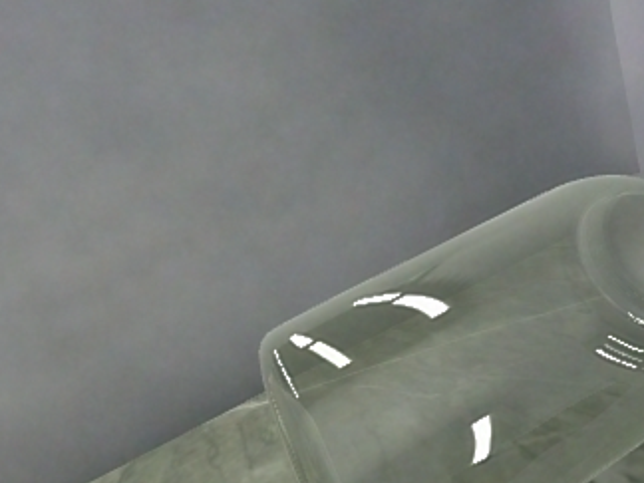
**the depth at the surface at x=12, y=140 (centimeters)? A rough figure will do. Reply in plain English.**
Maybe 21cm.

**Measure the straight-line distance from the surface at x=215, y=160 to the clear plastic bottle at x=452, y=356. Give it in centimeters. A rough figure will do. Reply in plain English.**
It comes to 20cm.

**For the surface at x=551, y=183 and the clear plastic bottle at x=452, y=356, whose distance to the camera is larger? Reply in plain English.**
It's the surface at x=551, y=183.

